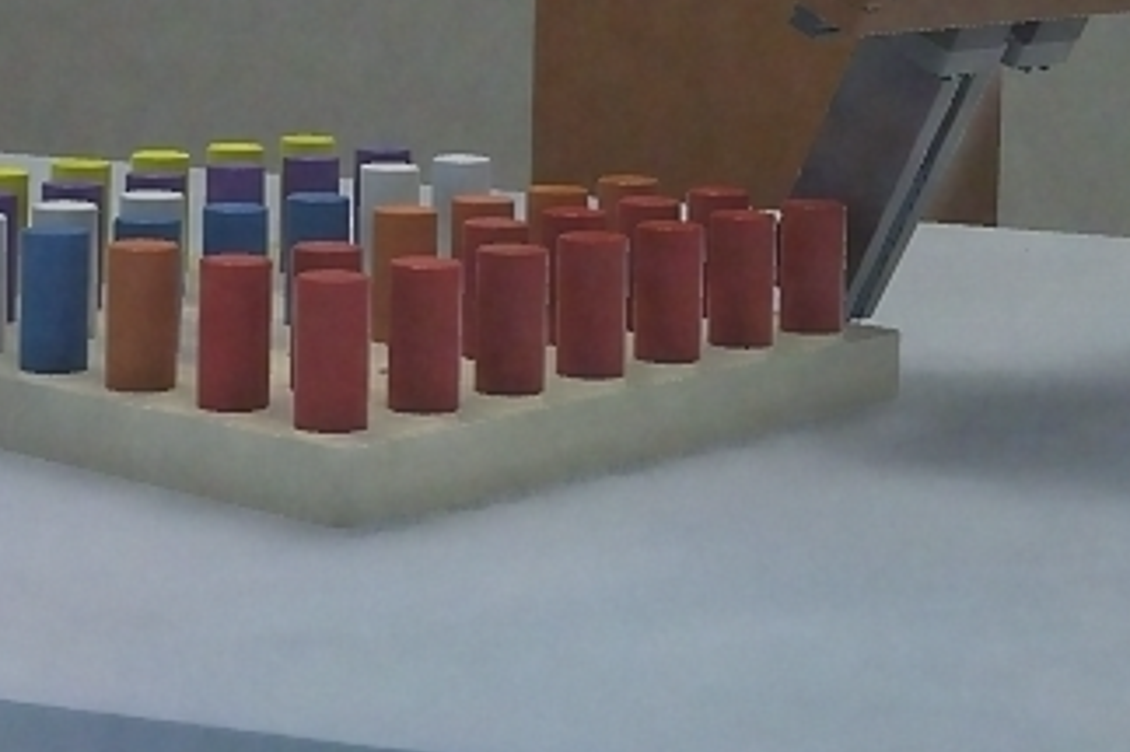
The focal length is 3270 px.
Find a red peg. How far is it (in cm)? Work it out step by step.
Position in the image: (498, 306)
Edge pixels: (508, 398), (513, 244)
Size in the image = √((513 - 508)² + (398 - 244)²) = 154 px
True size ≈ 3.1 cm
Depth = focal length · true size / size in the image = 3270 · 3.1 / 154 = 65.8 cm
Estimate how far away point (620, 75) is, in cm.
112.1
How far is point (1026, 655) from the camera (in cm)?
52.4
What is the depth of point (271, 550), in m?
0.58
